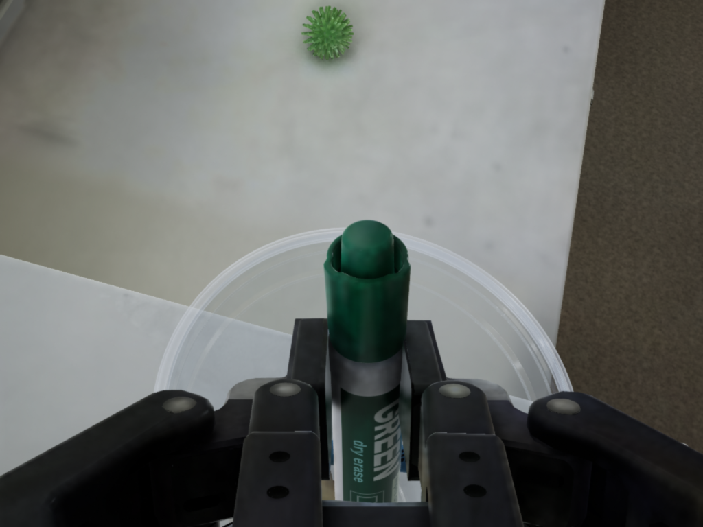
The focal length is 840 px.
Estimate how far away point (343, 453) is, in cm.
20.6
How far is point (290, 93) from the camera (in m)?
0.638
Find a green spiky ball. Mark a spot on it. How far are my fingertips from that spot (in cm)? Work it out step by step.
Where the fingertips would meet: pixel (366, 354), depth ≈ 19.9 cm
Green spiky ball: pixel (333, 38), depth ≈ 63.5 cm
Ahead = object depth - fingertip depth = 63.5 - 19.9 = 43.6 cm
Right of the fingertips ≈ -1.7 cm
Down from the fingertips ≈ -19.1 cm
Straight-line distance = √(ahead² + right² + down²) = √(43.6² + (-1.7)² + (-19.1)²) = 47.6 cm
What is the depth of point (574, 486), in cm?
14.6
